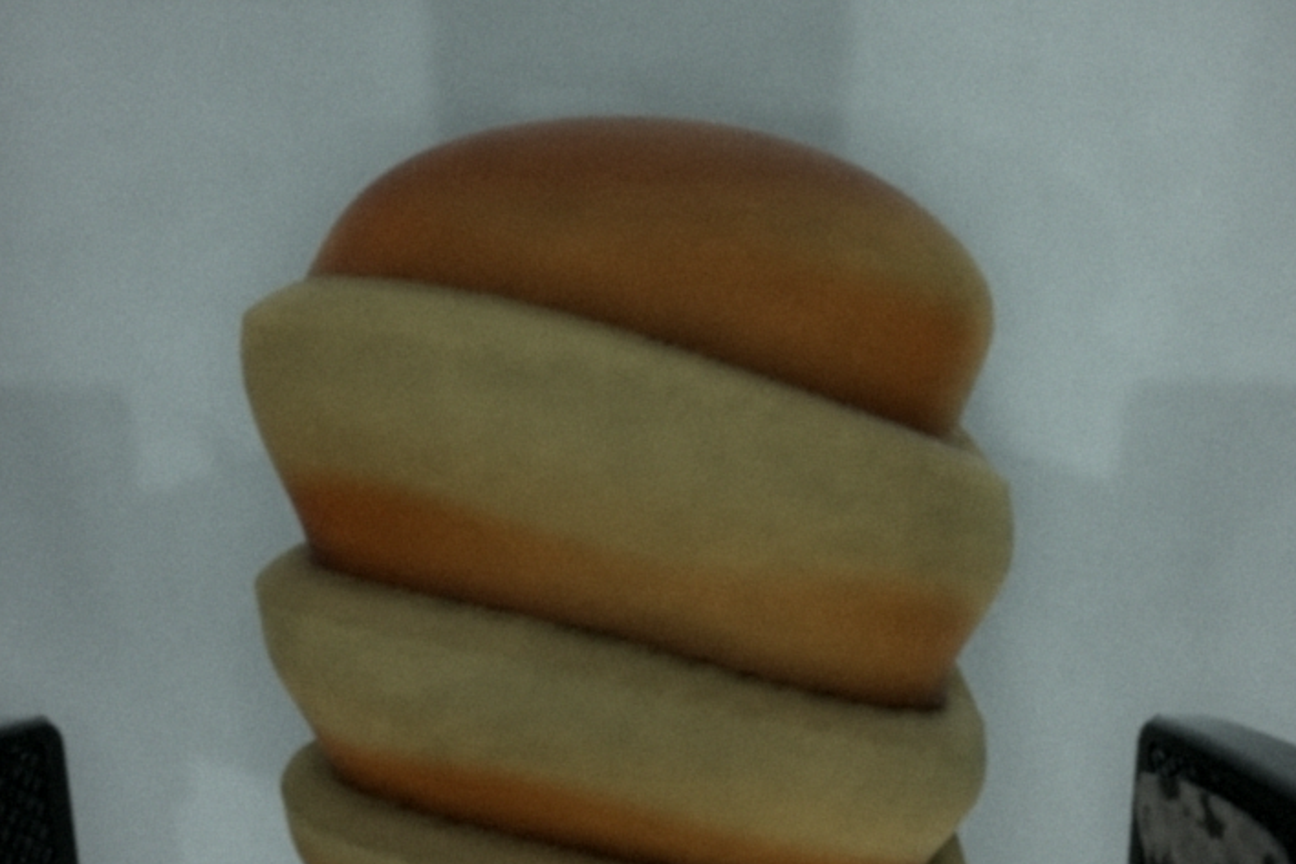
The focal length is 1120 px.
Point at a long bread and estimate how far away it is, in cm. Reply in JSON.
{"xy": [641, 540], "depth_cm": 7.7}
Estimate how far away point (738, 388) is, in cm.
7.5
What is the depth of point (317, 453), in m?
0.080
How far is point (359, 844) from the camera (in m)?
0.085
